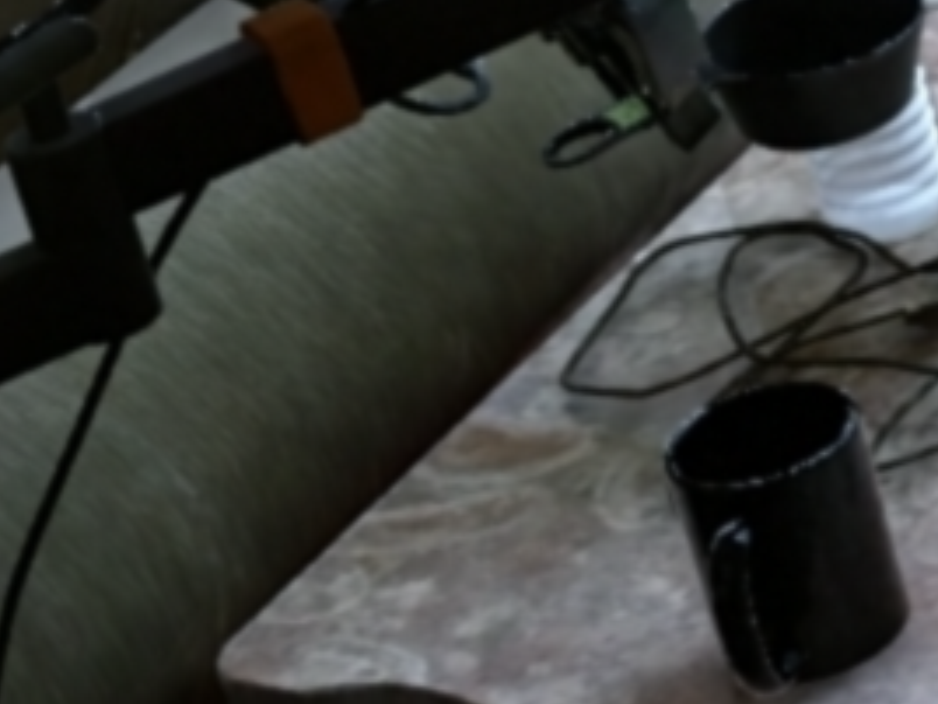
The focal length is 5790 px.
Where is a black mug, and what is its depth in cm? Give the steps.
Position in the image: (768, 583)
Endpoints: (746, 389), (832, 675)
Apparent size = √((832 − 746)² + (675 − 389)²) = 299 px
Real size ≈ 12.3 cm
Distance = focal length × real size / apparent size = 5790 × 12.3 / 299 = 238.2 cm
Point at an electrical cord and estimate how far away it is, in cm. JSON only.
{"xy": [827, 232], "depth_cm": 269.4}
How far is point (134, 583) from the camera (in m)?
2.472
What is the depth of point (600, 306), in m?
2.706
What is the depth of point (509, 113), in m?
2.707
